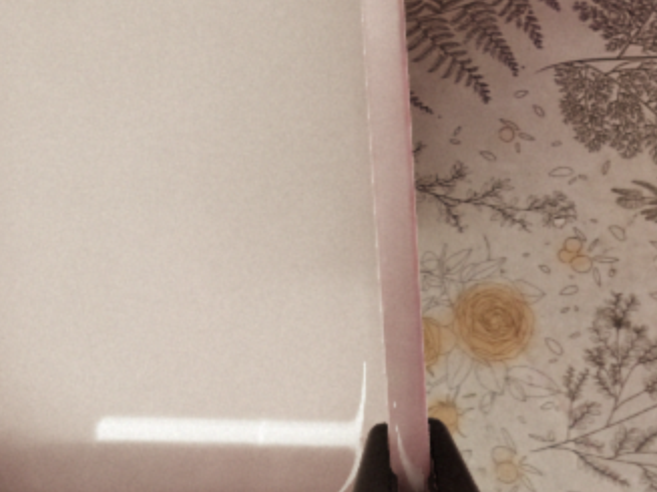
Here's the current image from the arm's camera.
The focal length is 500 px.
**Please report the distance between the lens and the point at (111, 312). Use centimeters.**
16.1

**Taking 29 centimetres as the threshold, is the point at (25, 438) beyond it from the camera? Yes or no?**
no

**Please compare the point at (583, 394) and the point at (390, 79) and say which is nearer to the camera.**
point at (390, 79)

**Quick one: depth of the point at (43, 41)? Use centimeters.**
14.5

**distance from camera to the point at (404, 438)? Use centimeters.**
7.9

